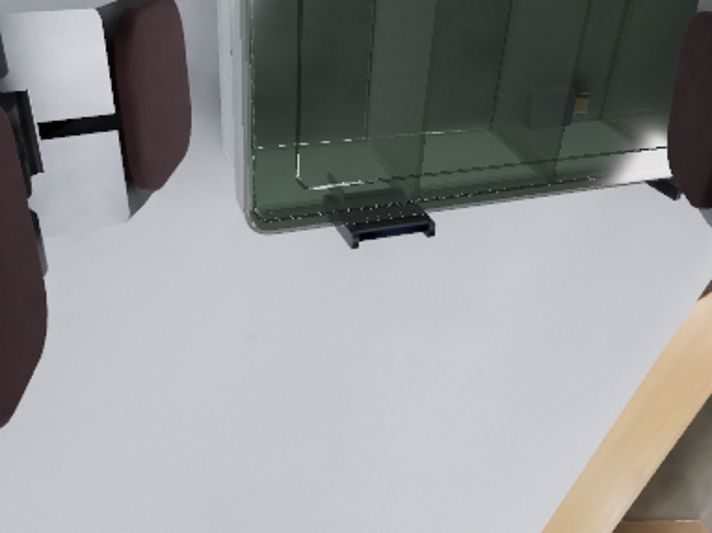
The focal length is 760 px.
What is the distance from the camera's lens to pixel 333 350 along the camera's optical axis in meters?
0.305

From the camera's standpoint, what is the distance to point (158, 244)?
0.251 meters

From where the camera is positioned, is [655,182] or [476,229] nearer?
[655,182]

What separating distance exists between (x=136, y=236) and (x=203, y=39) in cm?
6.7

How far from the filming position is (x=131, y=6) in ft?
0.389

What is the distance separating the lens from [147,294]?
0.855 ft

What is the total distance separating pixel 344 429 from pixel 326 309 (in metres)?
0.069

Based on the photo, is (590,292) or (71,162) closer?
(71,162)

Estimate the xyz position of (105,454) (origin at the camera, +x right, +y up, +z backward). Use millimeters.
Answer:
(-92, -69, -293)

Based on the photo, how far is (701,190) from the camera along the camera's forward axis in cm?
11.8

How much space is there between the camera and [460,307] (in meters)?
0.317

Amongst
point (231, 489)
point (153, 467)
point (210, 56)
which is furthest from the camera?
point (231, 489)

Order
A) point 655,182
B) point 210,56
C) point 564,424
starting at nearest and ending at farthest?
point 210,56, point 655,182, point 564,424

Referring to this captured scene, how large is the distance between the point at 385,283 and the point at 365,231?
0.083 metres

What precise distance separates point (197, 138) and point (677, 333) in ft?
1.005

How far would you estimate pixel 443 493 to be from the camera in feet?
1.267

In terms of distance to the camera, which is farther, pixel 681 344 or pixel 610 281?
pixel 681 344

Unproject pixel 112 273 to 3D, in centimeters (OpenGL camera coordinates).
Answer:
(-7.7, -0.2, -25.2)

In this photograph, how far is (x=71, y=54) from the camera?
10.9cm

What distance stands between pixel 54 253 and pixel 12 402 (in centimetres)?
17.4

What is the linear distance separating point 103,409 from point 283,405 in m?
0.068

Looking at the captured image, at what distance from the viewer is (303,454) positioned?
13.08 inches

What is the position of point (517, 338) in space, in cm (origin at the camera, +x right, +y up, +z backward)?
(7.3, -3.3, -34.1)
